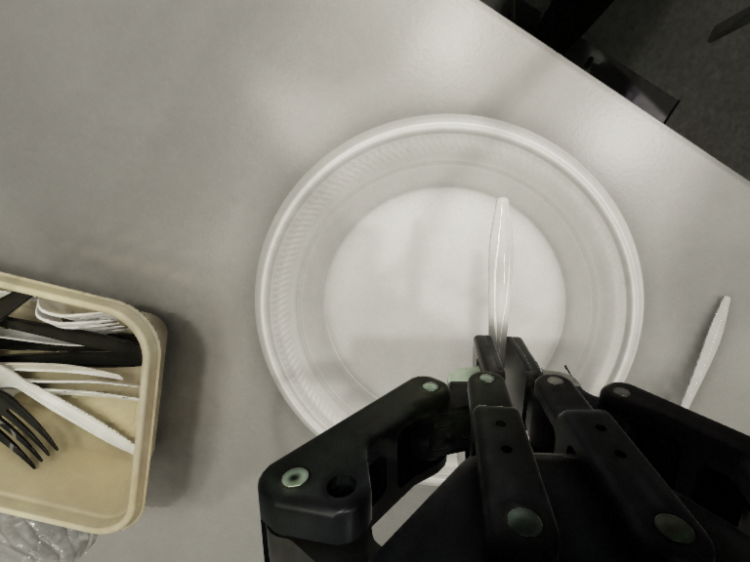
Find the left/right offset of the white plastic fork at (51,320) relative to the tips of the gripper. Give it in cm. Just about 25.7 centimetres to the left.
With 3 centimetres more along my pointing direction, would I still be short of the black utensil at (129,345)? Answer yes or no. Yes.
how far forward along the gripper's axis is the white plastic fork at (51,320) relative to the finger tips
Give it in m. The white plastic fork at (51,320) is 0.061 metres ahead.
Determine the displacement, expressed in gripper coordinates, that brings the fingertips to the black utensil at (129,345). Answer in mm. In the end effector's own frame, reaching the black utensil at (129,345) takes a move of 216 millimetres to the left, 25 millimetres down and 65 millimetres forward.
